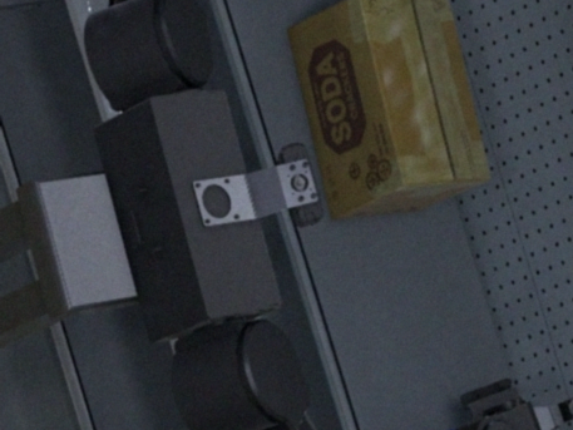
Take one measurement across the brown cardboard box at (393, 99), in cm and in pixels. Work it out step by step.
Real size ≈ 21.1 cm
Endpoints: (308, 120), (468, 82)
Size in pixels = √((468 − 308)² + (120 − 82)²) = 164 px
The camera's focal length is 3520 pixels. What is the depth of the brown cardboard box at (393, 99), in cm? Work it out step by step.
Depth = focal length × real size ÷ size in pixels = 3520 × 21.1 ÷ 164 = 452.9 cm
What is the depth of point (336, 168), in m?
4.485
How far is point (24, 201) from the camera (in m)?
3.987
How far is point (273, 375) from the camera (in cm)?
397.0
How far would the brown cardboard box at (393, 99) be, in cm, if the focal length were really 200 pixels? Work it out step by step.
Depth = focal length × real size ÷ size in pixels = 200 × 21.1 ÷ 164 = 25.7 cm
